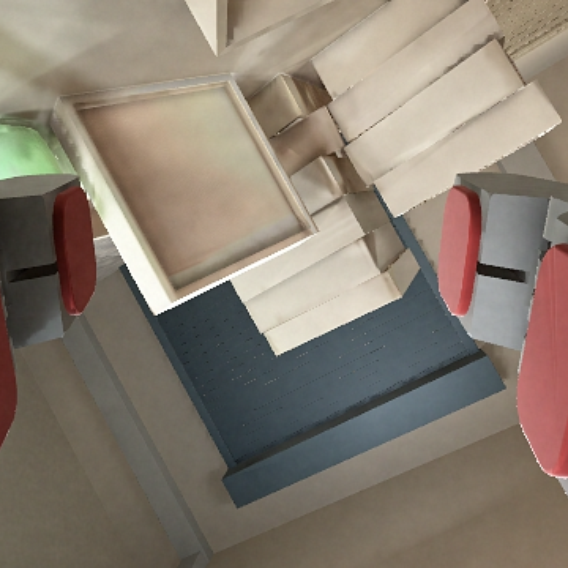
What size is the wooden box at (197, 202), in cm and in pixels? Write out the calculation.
Actual size ≈ 20.6 cm
Endpoints: (134, 86), (237, 275)
Size in pixels = √((237 − 134)² + (275 − 86)²) = 215 px
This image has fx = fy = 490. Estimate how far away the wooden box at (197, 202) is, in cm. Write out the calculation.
Depth = focal length × actual size ÷ size in pixels = 490 × 20.6 ÷ 215 = 46.9 cm
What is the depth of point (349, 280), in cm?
63.5
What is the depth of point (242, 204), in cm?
50.5
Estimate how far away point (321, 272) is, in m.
0.65
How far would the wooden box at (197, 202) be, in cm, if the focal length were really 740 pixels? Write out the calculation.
Depth = focal length × actual size ÷ size in pixels = 740 × 20.6 ÷ 215 = 70.9 cm
